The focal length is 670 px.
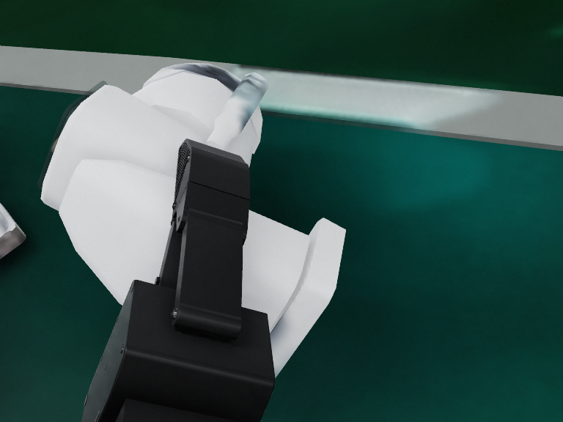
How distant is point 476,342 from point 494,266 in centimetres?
5.4

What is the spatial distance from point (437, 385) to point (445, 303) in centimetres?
5.3

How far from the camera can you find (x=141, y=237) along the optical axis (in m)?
0.297

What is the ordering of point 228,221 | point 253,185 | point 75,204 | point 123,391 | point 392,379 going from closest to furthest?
point 123,391 → point 228,221 → point 75,204 → point 392,379 → point 253,185

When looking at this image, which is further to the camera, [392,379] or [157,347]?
[392,379]

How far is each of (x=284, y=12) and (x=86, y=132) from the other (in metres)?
0.332

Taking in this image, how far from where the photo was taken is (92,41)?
0.631 metres

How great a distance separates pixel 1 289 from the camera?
480 millimetres

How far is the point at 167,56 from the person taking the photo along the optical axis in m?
0.599

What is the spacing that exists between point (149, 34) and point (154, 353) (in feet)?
1.514

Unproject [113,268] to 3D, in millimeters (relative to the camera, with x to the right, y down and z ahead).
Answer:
(-78, 27, 311)

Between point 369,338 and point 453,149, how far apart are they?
15.8 cm

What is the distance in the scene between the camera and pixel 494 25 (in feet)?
1.795

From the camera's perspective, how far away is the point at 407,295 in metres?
0.420

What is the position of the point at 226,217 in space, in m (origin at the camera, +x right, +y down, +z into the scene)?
(-0.022, 0.003, 0.268)

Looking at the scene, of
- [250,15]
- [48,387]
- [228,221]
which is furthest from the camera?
[250,15]

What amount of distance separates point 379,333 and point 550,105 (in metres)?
0.214

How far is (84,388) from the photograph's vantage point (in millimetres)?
423

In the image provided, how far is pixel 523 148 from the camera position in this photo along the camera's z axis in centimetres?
47.0

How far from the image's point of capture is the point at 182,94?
36.2 centimetres

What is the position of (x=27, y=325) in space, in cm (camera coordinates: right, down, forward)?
(-17.4, 7.9, 45.8)

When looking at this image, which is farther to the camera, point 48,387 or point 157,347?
point 48,387

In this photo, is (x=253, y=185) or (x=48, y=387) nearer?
(x=48, y=387)
